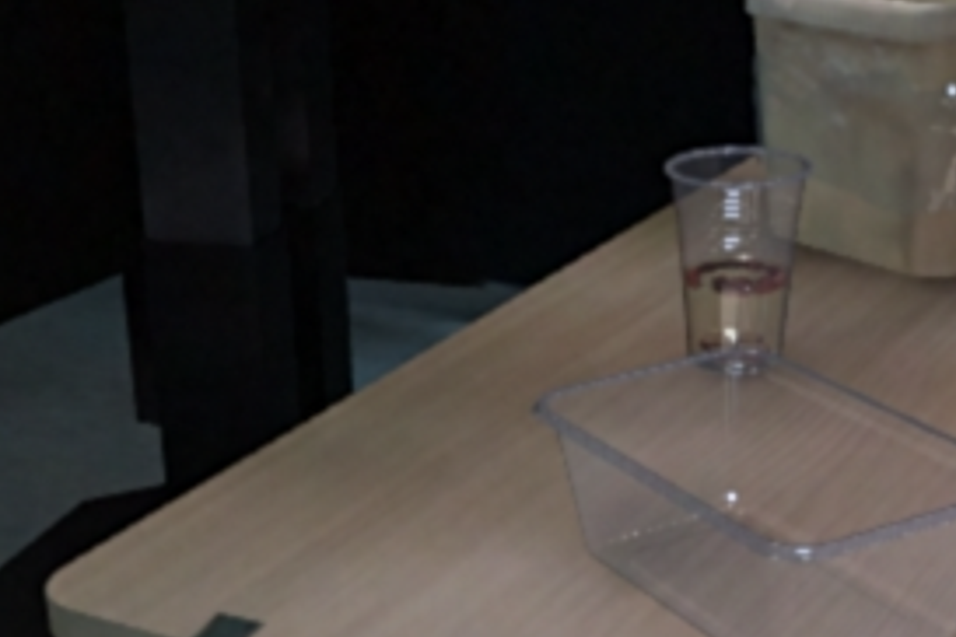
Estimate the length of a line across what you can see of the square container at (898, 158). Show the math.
Actual size ≈ 7.9 cm
Edge pixels: (898, 67), (898, 213)
Size in pixels = 213 − 67 = 146 px
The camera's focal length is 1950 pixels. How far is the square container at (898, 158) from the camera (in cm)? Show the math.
Depth = focal length × actual size / size in pixels = 1950 × 7.9 / 146 = 105.5 cm
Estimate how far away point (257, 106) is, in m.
1.209
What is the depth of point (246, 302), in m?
1.236
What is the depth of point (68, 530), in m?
1.684
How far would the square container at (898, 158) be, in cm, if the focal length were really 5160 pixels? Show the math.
Depth = focal length × actual size / size in pixels = 5160 × 7.9 / 146 = 279.2 cm
